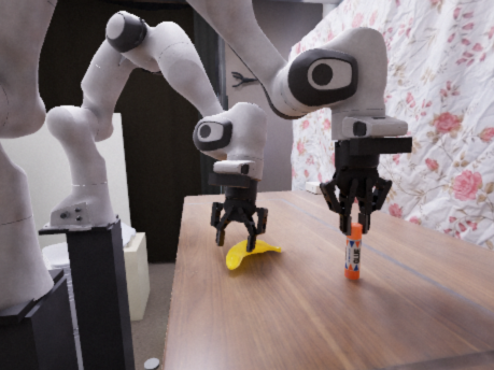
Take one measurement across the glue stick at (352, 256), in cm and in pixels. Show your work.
True size ≈ 7.8 cm
Opposite edges: (351, 279), (353, 239)
Size in the image = √((353 − 351)² + (279 − 239)²) = 40 px
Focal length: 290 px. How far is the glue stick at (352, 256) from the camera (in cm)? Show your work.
Depth = focal length × true size / size in the image = 290 × 7.8 / 40 = 56.5 cm
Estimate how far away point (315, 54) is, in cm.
43.6
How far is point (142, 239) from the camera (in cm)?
207.2
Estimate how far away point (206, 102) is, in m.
0.808
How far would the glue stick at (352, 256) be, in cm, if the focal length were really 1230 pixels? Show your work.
Depth = focal length × true size / size in the image = 1230 × 7.8 / 40 = 239.8 cm
